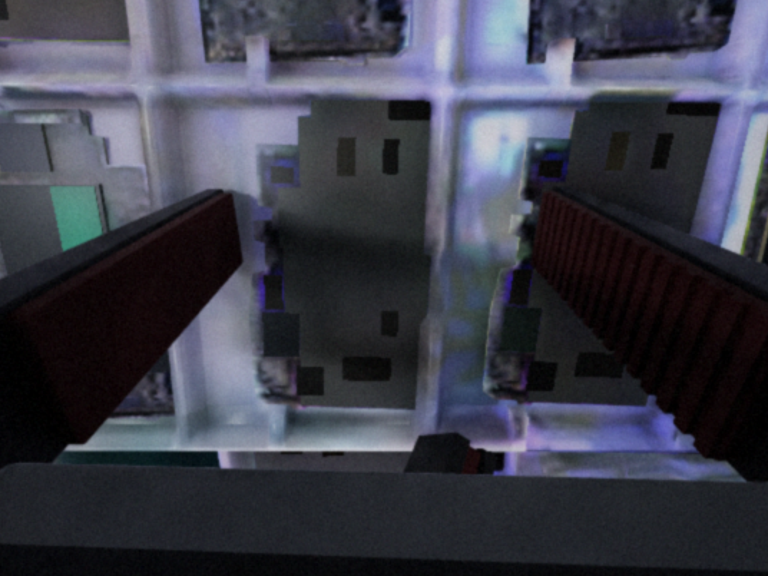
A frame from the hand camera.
Query: distance camera the dark board at column 366, row 245
In centimetres, please. Digits only.
Result: 11.4
Query: Set the gripper width for the dark board at column 366, row 245: how wide is it in centimetres? Digits only.
Result: 4.9
Query: How long is the dark board at column 366, row 245 in reality in centimetres? Digits only.
Result: 9.3
